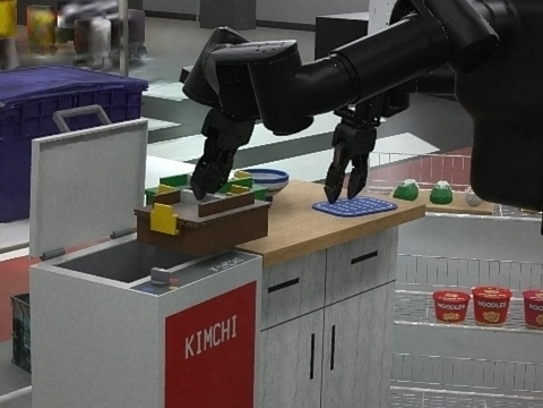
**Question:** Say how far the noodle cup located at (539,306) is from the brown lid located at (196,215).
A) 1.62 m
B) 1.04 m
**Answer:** B)

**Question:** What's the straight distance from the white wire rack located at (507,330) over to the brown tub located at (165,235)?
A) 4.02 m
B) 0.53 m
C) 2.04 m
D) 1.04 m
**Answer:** D)

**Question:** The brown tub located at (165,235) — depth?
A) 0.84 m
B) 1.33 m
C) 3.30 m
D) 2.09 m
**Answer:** D)

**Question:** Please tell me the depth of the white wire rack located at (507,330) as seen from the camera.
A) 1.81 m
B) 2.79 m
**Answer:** B)

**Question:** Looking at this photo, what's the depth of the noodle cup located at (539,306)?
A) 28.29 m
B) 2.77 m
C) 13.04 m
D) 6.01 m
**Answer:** B)

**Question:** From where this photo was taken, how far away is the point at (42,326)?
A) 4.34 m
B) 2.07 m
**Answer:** B)

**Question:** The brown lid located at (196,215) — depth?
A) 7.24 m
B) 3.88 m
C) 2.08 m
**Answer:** C)

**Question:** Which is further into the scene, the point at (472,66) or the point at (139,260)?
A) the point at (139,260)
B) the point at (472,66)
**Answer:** A)

